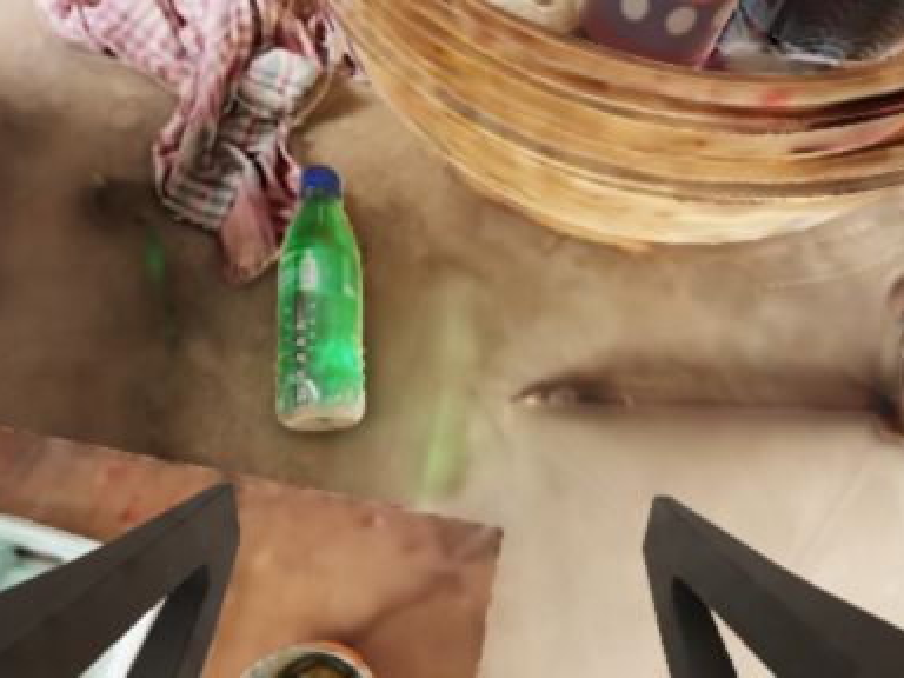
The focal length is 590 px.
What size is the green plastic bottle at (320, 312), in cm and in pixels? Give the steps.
Physical size ~ 16.4 cm
Opposite edges: (320, 186), (320, 430)
Size in pixels = 430 - 186 = 244 px
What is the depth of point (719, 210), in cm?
35.2
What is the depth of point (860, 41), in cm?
37.8
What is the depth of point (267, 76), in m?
0.446
